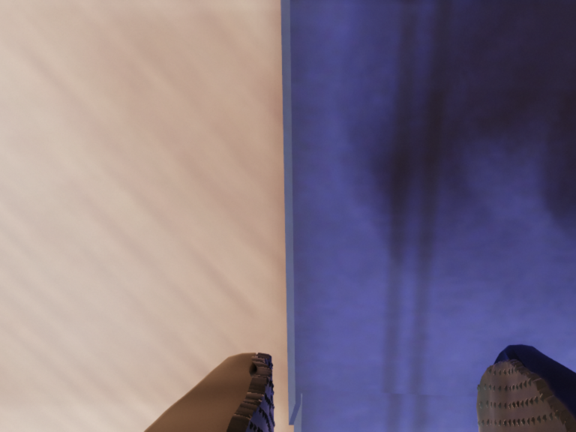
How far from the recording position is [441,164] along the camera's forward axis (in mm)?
98

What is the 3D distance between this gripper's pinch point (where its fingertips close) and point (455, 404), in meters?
0.037

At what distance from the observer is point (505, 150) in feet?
0.316

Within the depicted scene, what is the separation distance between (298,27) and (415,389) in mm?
56

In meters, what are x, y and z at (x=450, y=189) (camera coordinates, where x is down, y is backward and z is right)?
(-0.003, -0.099, 0.021)

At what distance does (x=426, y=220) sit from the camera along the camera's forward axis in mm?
101

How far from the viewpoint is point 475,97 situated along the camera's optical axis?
0.307ft

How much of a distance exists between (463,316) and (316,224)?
0.025m

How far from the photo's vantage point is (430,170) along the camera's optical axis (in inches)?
3.86

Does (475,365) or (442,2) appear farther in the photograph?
(475,365)

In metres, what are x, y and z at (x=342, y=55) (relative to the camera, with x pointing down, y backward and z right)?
(-0.019, -0.092, 0.006)

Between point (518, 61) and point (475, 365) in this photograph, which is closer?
point (518, 61)

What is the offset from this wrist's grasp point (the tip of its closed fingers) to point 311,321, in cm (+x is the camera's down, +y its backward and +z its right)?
(-0.5, -2.8, -0.6)

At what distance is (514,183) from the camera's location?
0.322ft

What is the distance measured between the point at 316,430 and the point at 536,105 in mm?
58

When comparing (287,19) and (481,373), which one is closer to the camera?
(287,19)

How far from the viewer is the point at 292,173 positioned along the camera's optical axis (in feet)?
0.326

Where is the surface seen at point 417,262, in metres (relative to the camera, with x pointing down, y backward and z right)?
(0.006, -0.104, 0.017)

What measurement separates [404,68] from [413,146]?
1.0cm

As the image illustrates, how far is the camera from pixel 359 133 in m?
0.096

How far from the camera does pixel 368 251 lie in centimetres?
10.4

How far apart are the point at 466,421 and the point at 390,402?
0.012 m
